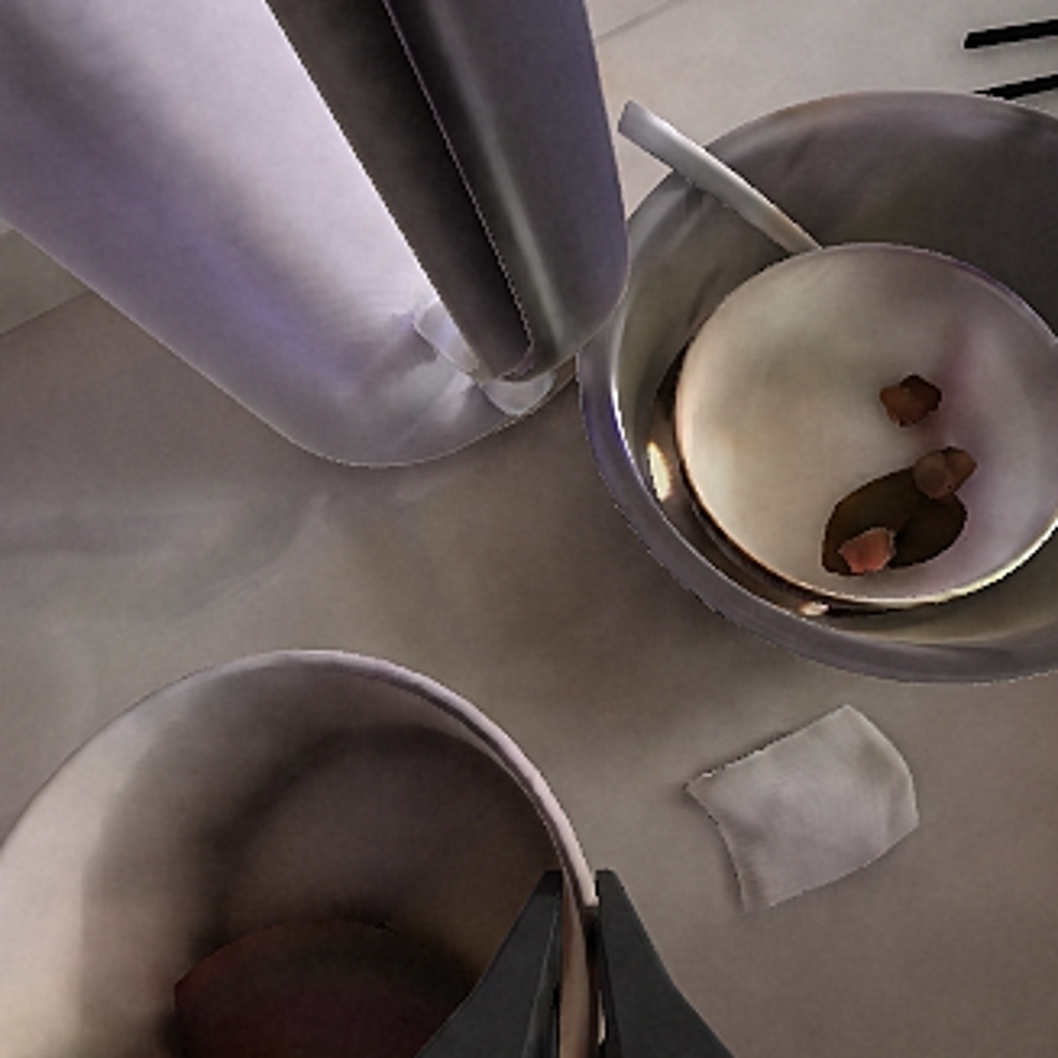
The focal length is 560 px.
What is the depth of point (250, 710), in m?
0.110
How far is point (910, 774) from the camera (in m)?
0.212
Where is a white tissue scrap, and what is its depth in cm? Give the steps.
Position in the image: (852, 787)
Edges: (728, 847), (905, 760)
Span in the image = sqrt((905 - 728)^2 + (847 - 760)^2) = 197 px
Actual span ≈ 7.5 cm
Distance from the camera = focal length * actual span / span in the image = 560 * 7.5 / 197 = 21.3 cm
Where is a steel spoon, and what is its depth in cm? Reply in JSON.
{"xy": [768, 215], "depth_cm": 20.7}
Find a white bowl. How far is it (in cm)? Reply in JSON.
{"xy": [807, 409], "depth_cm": 22.8}
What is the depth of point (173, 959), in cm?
12.2
